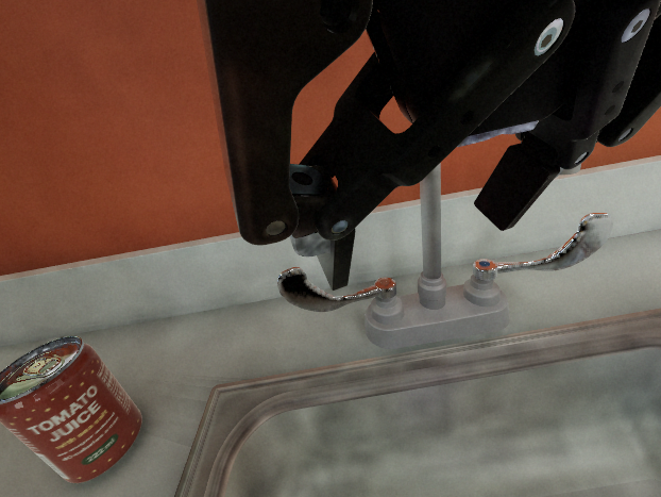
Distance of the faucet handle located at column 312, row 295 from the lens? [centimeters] From the viewpoint of this photo, the faucet handle located at column 312, row 295 is 25.8cm away.
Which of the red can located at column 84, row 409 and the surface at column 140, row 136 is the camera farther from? Of the red can located at column 84, row 409 and the surface at column 140, row 136, the one sitting further away is the surface at column 140, row 136.
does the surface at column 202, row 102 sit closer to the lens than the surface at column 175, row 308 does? Yes.
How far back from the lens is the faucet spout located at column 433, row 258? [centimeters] The distance from the camera to the faucet spout located at column 433, row 258 comes out to 26.4cm.
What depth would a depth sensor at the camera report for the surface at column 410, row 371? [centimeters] In camera coordinates, the surface at column 410, row 371 has a depth of 26.3cm.
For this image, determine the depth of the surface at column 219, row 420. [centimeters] From the viewpoint of this photo, the surface at column 219, row 420 is 25.5cm away.
